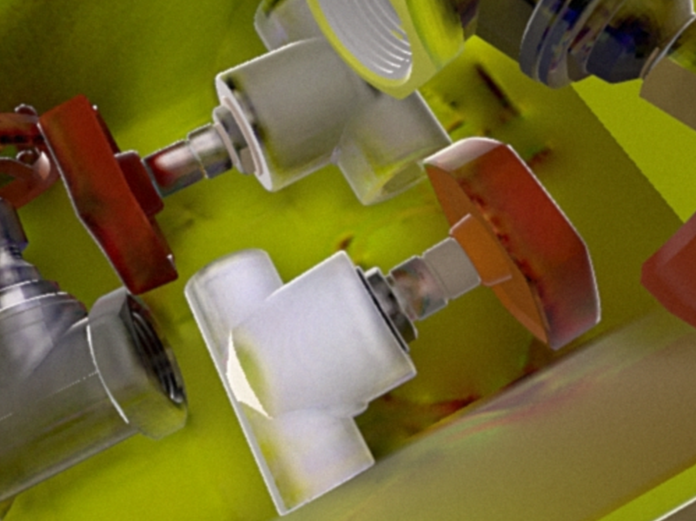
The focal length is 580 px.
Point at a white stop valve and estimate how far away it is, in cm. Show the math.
Position in the image: (303, 403)
Opposite edges: (230, 397), (574, 229)
Apparent size = √((574 − 230)² + (397 − 229)²) = 383 px
Actual size ≈ 9.0 cm
Distance from the camera = focal length × actual size ÷ apparent size = 580 × 9.0 ÷ 383 = 13.6 cm
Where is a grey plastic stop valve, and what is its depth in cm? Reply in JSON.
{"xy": [286, 102], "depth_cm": 16.0}
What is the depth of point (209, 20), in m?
0.19
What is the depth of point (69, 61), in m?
0.18
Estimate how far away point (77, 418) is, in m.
0.14
